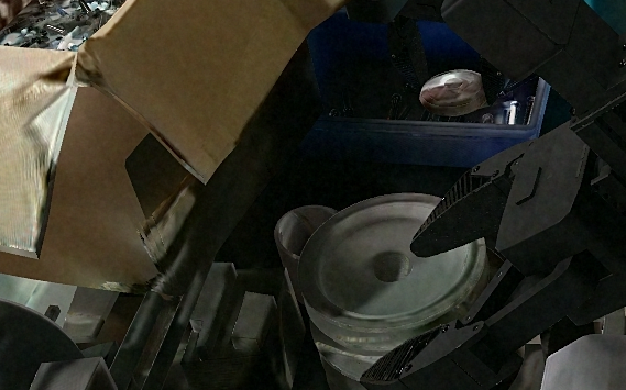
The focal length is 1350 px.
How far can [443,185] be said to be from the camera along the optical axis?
138.4 centimetres

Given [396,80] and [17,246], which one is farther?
[396,80]

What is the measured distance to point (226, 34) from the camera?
3.507 feet

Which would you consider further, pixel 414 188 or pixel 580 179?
pixel 414 188

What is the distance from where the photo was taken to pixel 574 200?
0.575 metres

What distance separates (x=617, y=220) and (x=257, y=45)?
1.793ft

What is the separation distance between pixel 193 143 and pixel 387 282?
23.6 centimetres

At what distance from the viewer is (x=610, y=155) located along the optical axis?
22.26 inches

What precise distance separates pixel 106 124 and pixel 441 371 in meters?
0.487

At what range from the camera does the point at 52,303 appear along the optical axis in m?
2.286

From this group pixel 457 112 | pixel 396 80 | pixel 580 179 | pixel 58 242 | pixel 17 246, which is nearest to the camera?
pixel 580 179

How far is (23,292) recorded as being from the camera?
2323 mm

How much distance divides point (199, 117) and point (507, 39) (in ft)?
1.647

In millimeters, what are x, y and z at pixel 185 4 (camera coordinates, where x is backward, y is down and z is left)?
(-1050, -148, 99)

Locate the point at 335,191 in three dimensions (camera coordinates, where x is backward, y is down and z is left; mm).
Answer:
(-1413, -4, -23)

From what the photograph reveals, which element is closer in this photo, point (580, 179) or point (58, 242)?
point (580, 179)

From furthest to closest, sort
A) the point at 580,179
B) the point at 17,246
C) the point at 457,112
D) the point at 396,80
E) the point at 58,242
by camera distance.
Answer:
the point at 396,80, the point at 457,112, the point at 58,242, the point at 17,246, the point at 580,179

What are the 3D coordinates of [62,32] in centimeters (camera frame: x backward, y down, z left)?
(-119.0, -14.3, 22.0)

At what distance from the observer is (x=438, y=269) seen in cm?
114.2

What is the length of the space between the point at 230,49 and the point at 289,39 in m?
0.063

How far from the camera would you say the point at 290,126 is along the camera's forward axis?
124.8 centimetres

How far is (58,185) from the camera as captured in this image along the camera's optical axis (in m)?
1.078

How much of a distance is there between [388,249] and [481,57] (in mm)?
270
